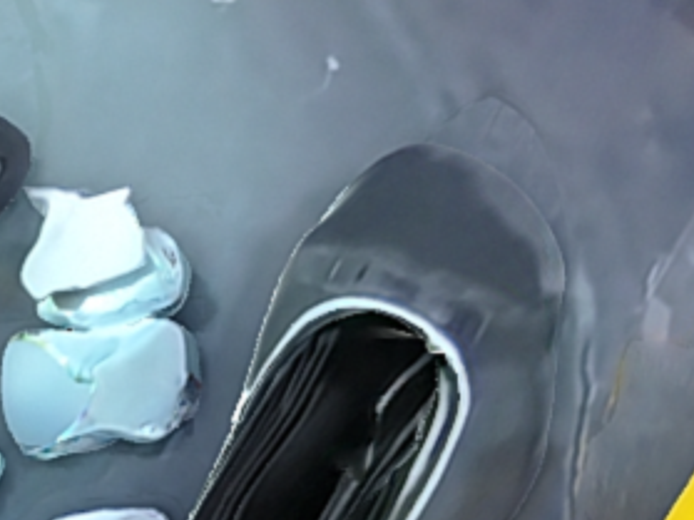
Input: Let me check the distance from the surface at [560, 105] to the surface at [145, 294].
Options: 11.2 inches | 16.4 inches
Output: 11.2 inches
Input: In terms of distance to the camera, which is greater: the surface at [384, 376] or the surface at [560, 105]?
Options: the surface at [560, 105] | the surface at [384, 376]
Output: the surface at [560, 105]
Input: Please tell me whether the surface at [317, 389] or the surface at [563, 185] is farther from the camera.
Options: the surface at [563, 185] | the surface at [317, 389]
Output: the surface at [563, 185]
